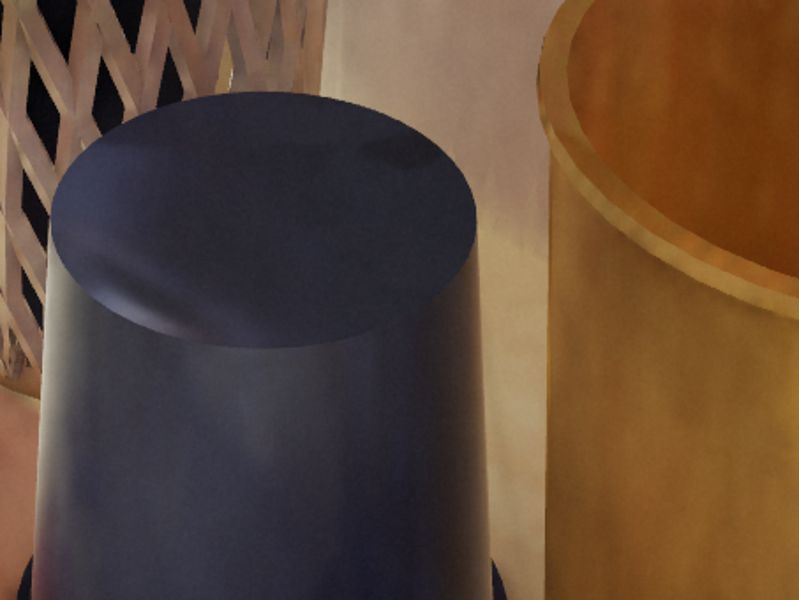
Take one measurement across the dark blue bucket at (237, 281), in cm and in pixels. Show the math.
Physical size ≈ 22.8 cm
Edges: (37, 460), (486, 460)
Size in pixels = 486 − 37 = 449 px
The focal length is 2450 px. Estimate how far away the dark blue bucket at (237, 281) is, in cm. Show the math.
Depth = focal length × physical size / size in pixels = 2450 × 22.8 / 449 = 124.4 cm
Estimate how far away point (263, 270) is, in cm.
116.0
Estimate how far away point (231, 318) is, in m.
1.134
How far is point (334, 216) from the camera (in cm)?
119.0
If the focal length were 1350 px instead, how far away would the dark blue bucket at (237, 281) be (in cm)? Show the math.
Depth = focal length × physical size / size in pixels = 1350 × 22.8 / 449 = 68.6 cm
